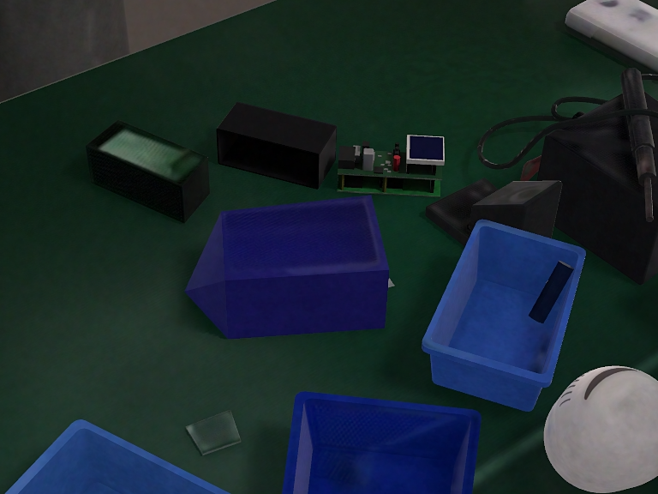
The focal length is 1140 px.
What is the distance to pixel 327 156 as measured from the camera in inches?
39.22

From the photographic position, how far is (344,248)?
0.852 metres

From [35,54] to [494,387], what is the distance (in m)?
0.640

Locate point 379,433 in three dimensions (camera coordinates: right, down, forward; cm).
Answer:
(3.4, 12.7, 77.5)

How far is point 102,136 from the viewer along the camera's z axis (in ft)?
3.209

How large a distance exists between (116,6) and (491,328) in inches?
22.79

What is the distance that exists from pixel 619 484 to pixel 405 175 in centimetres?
35.2

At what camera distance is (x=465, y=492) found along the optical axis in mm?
710

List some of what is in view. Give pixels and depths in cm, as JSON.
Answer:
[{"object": "white round speaker", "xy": [620, 412], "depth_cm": 71.2}, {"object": "black rectangular box", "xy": [239, 147], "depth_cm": 103.5}, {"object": "purple bin", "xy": [279, 269], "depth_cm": 83.2}, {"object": "soldering iron", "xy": [646, 153], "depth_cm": 88.4}, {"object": "green circuit board", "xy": [418, 173], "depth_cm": 98.1}]

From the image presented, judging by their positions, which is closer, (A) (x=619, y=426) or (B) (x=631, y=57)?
(A) (x=619, y=426)

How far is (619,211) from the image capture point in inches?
35.27

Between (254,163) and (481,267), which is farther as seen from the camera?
(254,163)

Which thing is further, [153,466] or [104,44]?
[104,44]

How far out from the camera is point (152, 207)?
38.10 inches

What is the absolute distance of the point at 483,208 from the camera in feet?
3.022

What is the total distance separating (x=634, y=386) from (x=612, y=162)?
0.238m

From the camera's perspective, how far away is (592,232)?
931 millimetres

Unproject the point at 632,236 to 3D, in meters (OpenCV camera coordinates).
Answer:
(0.239, -0.008, 0.897)
